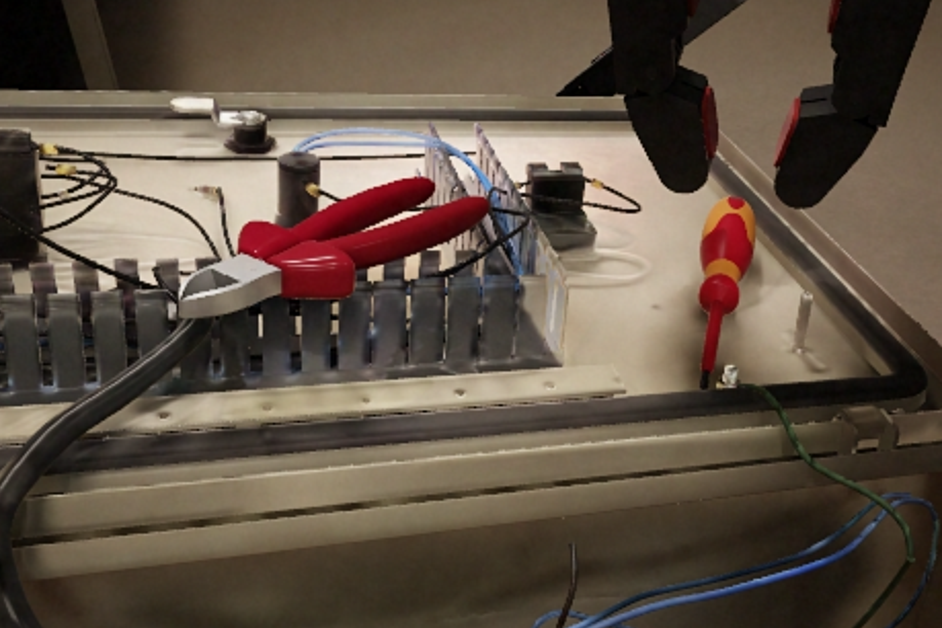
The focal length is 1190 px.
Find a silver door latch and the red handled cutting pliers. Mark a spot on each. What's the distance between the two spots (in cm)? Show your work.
Silver door latch: pixel (185, 105), depth ≈ 67.7 cm
Red handled cutting pliers: pixel (317, 263), depth ≈ 44.7 cm
Gap across the image ≈ 16.3 cm
Depth gap = 67.7 − 44.7 = 23.0 cm
Total distance = √(gap across the image² + depth gap²) = √(16.3² + 23.0²) = 28.2 cm
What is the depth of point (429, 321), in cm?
48.9
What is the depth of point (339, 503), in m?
0.428
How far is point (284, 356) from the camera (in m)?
0.475
